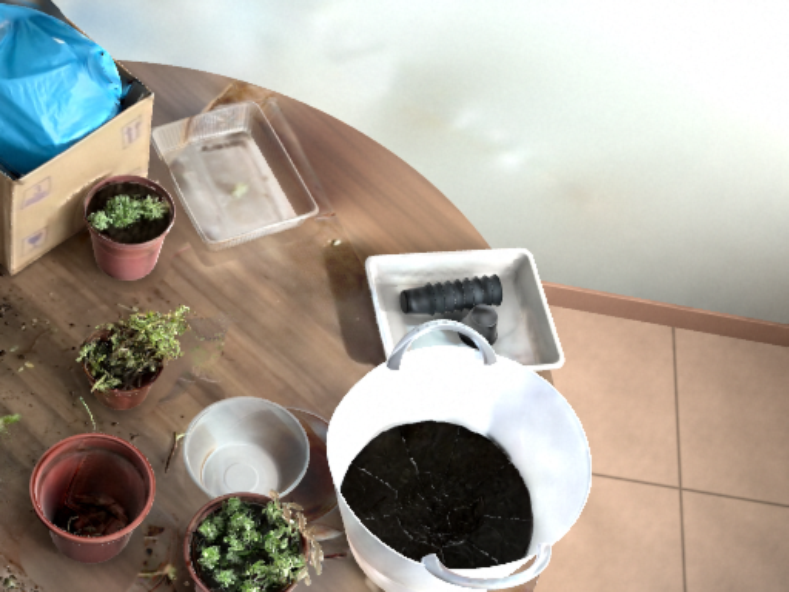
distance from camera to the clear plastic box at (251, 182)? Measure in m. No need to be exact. 2.2 m
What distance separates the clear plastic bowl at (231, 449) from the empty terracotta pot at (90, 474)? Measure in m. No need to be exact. 0.2 m
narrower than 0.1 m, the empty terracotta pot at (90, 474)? no
